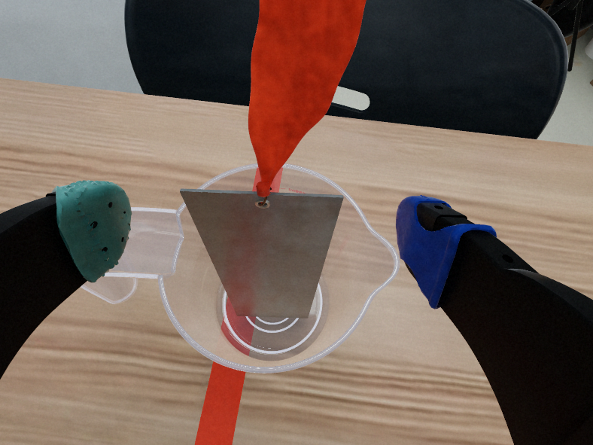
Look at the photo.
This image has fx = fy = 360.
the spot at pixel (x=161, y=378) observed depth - 21.4cm.
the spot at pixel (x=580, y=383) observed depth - 7.1cm.
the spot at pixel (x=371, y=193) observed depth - 27.2cm.
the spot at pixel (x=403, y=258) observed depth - 12.0cm.
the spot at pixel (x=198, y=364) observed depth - 21.8cm.
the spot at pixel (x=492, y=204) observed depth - 27.1cm.
